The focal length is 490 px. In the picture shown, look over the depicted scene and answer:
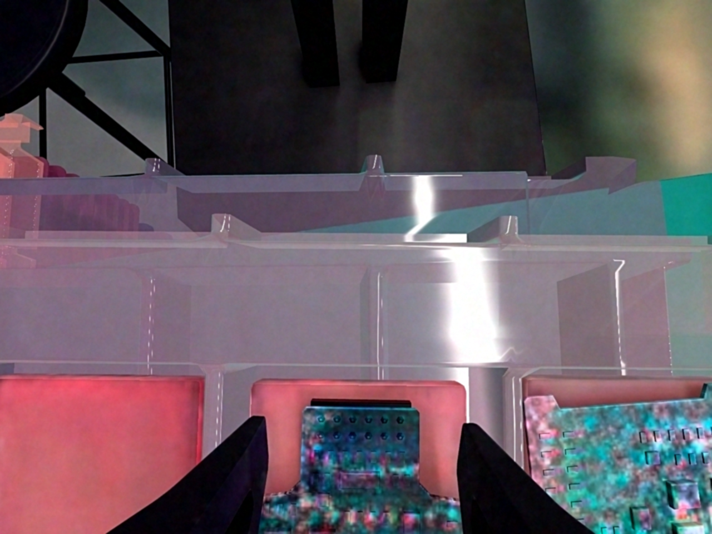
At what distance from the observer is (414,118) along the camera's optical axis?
81.4cm

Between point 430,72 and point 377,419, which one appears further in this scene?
point 430,72

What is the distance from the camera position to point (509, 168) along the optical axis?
803mm

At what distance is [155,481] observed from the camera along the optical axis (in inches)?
5.14

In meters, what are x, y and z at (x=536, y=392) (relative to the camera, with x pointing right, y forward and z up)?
(0.048, 0.131, -0.034)

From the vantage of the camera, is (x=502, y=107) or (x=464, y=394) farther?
(x=502, y=107)

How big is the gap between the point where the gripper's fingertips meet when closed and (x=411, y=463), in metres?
0.023

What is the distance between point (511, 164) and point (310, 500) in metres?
0.765

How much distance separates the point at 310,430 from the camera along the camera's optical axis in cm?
12.5

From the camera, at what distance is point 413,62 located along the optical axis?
82.4 cm

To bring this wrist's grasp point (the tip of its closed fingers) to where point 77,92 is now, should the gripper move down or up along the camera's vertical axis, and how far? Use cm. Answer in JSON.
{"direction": "up", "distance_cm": 26.4}

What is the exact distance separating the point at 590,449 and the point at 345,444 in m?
0.062

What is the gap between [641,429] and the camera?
4.88 inches

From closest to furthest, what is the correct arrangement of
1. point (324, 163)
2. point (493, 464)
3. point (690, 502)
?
point (493, 464) < point (690, 502) < point (324, 163)

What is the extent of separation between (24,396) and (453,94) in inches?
31.34

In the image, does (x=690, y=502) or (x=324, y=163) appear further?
(x=324, y=163)

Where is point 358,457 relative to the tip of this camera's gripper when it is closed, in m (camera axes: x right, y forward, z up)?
(-0.001, 0.016, -0.009)

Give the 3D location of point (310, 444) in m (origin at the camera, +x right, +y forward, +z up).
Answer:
(-0.012, 0.124, -0.045)

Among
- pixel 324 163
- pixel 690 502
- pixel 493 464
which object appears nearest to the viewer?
pixel 493 464

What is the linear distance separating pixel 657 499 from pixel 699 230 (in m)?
0.106

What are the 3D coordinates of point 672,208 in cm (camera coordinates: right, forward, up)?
(11.7, 18.2, 2.1)

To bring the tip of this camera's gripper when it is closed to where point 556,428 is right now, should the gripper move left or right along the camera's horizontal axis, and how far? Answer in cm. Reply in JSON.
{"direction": "right", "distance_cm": 4.9}

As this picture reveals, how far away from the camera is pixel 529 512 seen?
7.0 cm

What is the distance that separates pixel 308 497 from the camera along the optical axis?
0.123 metres

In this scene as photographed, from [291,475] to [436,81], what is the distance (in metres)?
0.795

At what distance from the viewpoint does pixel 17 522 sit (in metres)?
0.130

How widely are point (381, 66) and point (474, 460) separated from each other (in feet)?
2.501
